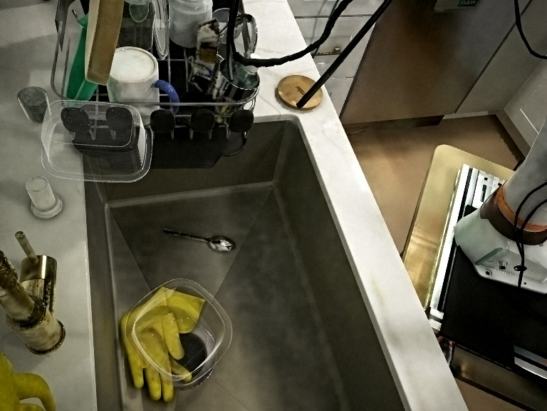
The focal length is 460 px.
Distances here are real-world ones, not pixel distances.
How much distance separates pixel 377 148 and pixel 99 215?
5.153ft

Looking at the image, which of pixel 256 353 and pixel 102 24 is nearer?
pixel 102 24

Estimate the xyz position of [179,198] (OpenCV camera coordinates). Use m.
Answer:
(-0.211, -0.017, 1.026)

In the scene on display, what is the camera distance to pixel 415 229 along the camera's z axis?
104.0 cm

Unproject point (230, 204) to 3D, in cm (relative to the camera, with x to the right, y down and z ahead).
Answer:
(-9.8, -0.2, 104.1)

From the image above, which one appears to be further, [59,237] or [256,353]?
[256,353]

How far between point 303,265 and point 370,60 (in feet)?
3.62

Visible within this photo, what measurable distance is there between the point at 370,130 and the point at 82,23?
1726mm

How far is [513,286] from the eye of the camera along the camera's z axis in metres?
0.94

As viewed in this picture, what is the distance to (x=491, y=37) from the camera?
1843mm

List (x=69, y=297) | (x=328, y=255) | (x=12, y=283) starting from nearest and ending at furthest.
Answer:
1. (x=12, y=283)
2. (x=69, y=297)
3. (x=328, y=255)

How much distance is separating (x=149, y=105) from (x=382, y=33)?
124.0 cm

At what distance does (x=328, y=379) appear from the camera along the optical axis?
2.819 feet

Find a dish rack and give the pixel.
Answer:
(206, 123)

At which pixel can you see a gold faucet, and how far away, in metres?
[50,336], 0.568 metres

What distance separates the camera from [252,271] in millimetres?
963

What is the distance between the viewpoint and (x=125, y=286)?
899 millimetres

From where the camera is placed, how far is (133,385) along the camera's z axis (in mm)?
804

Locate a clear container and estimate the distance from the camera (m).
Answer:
(114, 140), 0.633 m

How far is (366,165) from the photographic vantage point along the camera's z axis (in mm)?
2124
